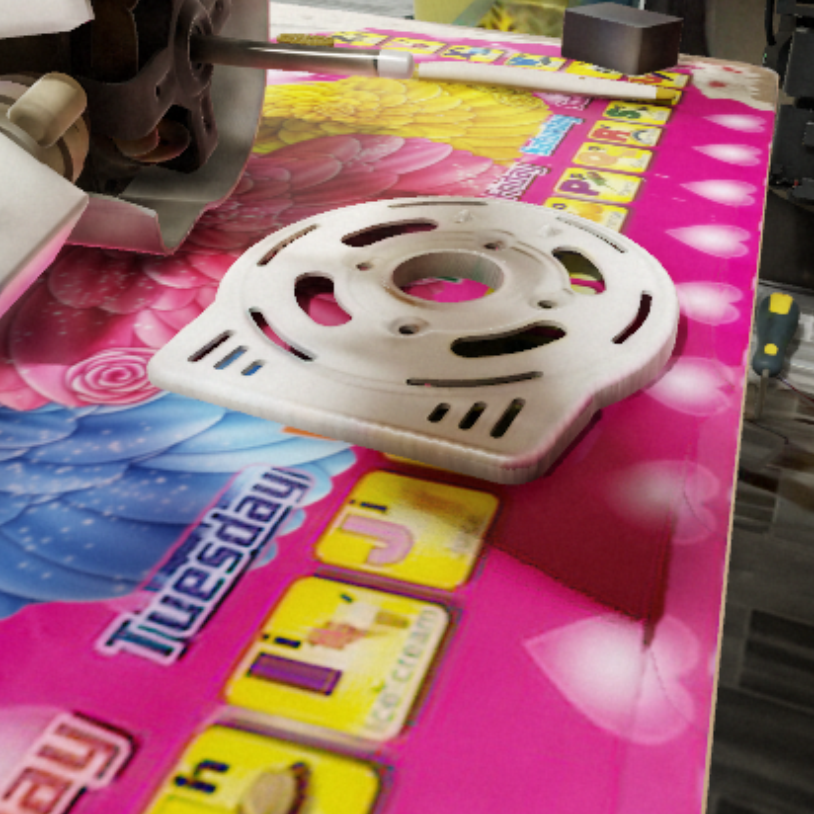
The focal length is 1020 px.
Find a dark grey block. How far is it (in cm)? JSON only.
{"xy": [611, 22], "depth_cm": 50.8}
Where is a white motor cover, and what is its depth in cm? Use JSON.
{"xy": [364, 348], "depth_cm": 23.4}
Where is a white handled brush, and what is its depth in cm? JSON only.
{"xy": [429, 70], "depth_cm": 46.3}
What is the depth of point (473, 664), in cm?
16.1
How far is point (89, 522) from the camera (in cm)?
18.4
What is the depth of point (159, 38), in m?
0.285
